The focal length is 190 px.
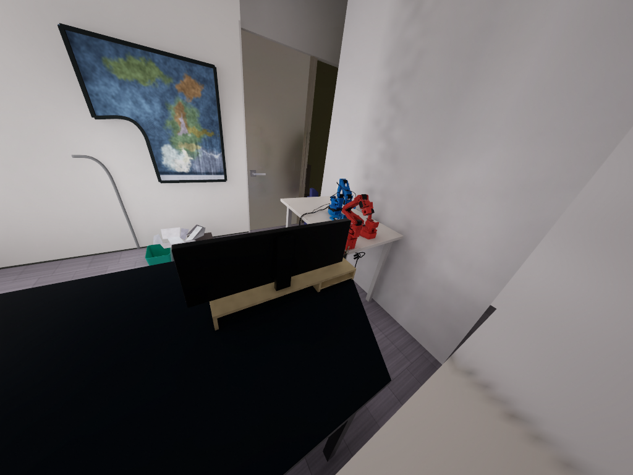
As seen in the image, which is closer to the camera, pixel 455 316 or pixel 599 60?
pixel 599 60

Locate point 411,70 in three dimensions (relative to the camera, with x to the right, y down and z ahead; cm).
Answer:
(61.0, -107.5, 123.5)

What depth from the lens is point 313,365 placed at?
0.584m

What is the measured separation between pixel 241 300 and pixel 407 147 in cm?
139.9

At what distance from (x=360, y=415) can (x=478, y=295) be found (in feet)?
3.148

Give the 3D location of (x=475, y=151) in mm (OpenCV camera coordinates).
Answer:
(852, -458, 1028)

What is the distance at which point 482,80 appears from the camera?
0.961 metres

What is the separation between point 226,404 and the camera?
0.477 m

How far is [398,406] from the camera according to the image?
1125 mm

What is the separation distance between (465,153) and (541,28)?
1.603 feet

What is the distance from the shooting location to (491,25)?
0.904 metres

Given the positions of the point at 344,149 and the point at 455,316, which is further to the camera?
the point at 344,149

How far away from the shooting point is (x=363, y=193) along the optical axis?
1.752 metres

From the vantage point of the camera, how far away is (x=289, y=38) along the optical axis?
6.297ft

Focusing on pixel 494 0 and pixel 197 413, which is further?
pixel 494 0

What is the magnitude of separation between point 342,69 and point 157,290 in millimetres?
2190

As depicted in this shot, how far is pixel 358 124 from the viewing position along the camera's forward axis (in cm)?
169.0
